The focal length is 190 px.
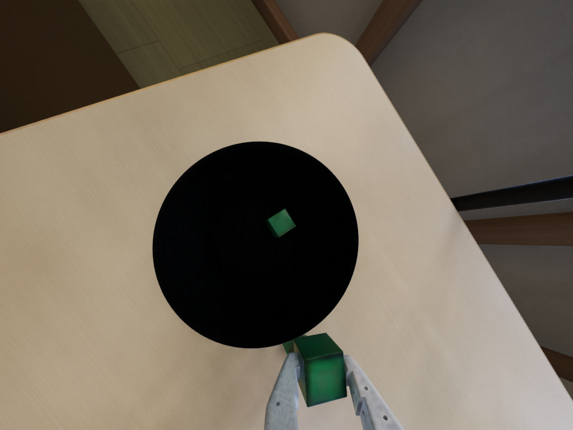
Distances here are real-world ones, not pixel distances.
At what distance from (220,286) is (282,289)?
55 millimetres

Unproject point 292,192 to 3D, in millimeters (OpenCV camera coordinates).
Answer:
(6, -21, 178)

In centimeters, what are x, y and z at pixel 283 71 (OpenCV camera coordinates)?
(-0.3, -17.5, 23.0)

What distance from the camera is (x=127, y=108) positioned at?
18.0cm

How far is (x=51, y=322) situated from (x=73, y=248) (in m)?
0.057

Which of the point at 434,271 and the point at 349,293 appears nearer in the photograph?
the point at 349,293

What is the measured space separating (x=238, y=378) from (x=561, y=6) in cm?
97.9

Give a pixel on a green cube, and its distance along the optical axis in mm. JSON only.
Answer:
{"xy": [324, 375], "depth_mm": 88}

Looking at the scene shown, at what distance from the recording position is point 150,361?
161 mm

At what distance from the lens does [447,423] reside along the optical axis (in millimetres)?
231

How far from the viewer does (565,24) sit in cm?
44.9

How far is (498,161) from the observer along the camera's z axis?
0.682 m

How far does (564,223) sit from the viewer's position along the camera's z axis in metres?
0.588

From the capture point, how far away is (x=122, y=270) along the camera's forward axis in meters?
0.164

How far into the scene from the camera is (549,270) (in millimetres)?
743

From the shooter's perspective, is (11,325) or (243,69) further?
(243,69)

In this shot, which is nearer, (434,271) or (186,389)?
(186,389)

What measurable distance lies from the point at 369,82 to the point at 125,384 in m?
0.424

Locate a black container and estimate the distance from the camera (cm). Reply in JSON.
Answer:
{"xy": [224, 274], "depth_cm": 17.8}
